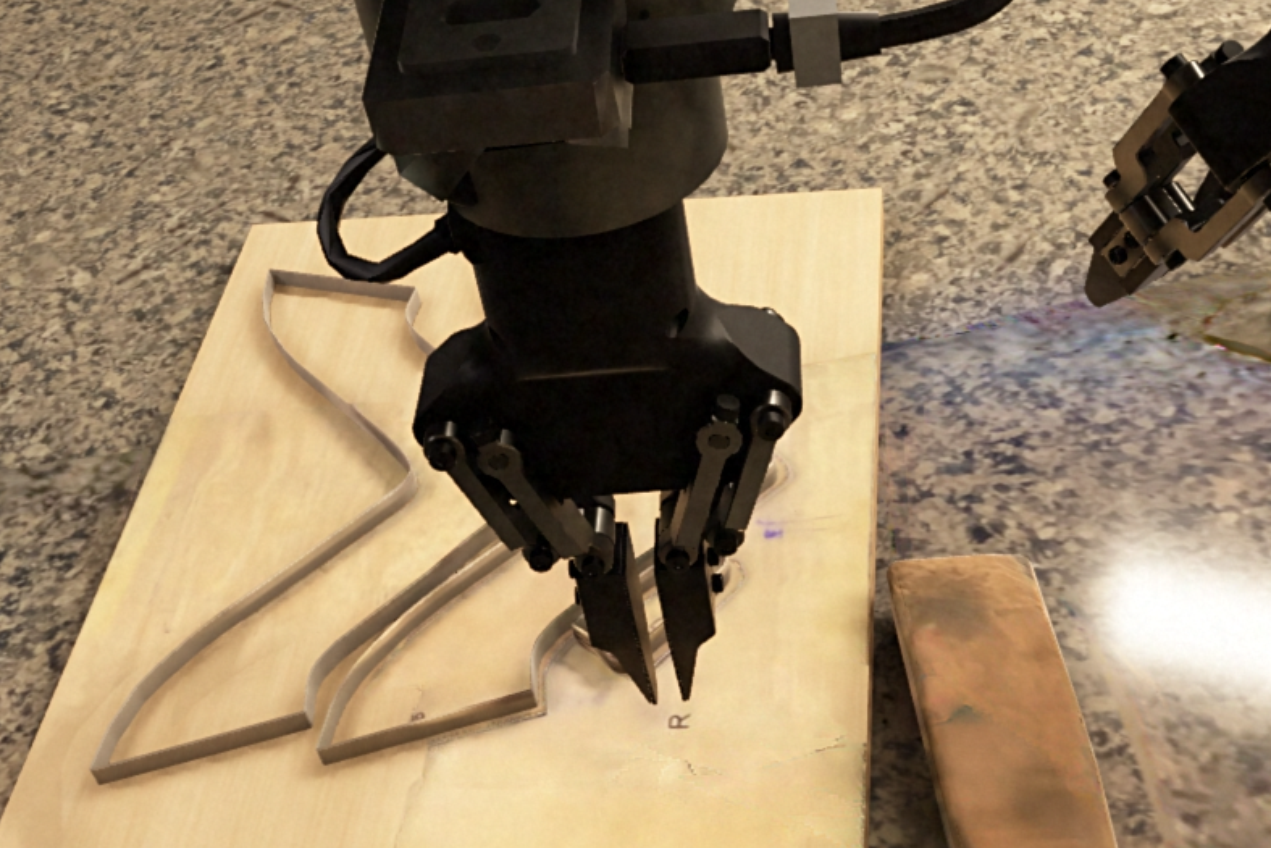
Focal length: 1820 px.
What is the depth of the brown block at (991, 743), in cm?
52.3
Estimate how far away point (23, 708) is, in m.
0.620
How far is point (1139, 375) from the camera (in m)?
0.663
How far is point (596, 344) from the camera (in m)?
0.398
